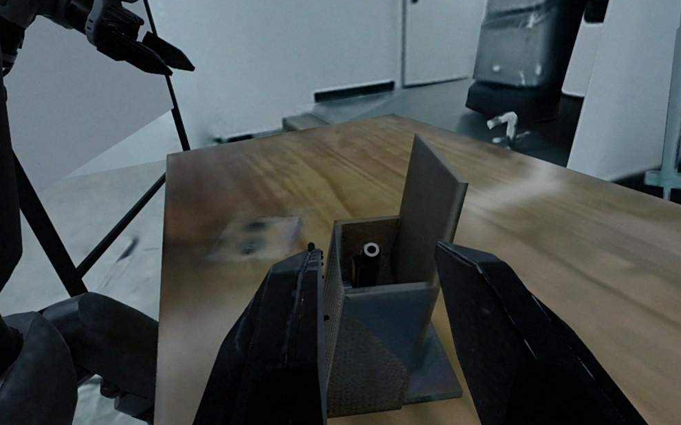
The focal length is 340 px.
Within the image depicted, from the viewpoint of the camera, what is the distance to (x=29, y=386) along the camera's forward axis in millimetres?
267

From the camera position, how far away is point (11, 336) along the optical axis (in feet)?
0.923

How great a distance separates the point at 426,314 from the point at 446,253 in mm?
112

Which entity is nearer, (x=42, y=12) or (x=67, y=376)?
(x=67, y=376)

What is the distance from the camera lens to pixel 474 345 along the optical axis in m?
0.072

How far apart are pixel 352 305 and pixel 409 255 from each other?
5.6 centimetres

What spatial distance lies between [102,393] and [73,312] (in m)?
0.128

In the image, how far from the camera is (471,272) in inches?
2.84

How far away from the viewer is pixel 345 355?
201 millimetres

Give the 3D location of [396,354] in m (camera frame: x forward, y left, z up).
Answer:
(0.203, -0.033, -0.084)

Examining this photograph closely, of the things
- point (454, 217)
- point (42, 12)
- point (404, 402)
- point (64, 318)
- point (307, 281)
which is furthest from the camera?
point (42, 12)

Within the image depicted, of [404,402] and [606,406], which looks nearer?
[606,406]

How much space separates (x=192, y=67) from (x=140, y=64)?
0.328ft

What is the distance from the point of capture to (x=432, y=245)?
0.605ft

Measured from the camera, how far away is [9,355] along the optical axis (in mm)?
271

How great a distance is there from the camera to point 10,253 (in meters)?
0.259

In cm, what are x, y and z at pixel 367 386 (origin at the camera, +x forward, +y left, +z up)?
(21.3, -1.6, -10.7)
